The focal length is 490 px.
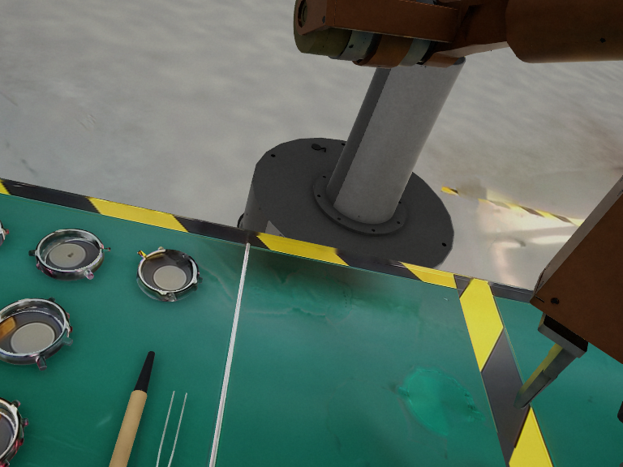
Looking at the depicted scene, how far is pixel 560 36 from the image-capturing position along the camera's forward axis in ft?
0.965

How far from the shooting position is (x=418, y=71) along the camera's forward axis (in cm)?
93.4

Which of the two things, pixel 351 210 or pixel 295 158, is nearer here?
pixel 351 210

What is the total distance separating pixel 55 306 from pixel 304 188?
92.4 centimetres

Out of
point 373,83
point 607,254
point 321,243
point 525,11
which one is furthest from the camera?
point 321,243

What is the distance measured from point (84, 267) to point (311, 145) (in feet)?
3.499

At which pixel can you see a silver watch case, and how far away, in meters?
(62, 254), 0.376 meters

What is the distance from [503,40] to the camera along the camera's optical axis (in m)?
0.351

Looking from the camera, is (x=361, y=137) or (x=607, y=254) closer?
(x=607, y=254)

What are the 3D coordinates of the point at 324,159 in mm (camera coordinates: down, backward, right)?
(-206, -1353, 37)

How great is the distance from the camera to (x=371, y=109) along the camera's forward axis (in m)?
1.028

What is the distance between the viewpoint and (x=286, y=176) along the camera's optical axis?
124.8cm

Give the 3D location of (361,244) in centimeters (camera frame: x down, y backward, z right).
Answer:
(2.6, -113.5, 11.6)

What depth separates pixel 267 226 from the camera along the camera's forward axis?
1.117 metres

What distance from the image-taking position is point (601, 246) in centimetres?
25.5

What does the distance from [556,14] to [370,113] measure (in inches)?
29.73

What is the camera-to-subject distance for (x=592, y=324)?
0.890 feet

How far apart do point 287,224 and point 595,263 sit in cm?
88.0
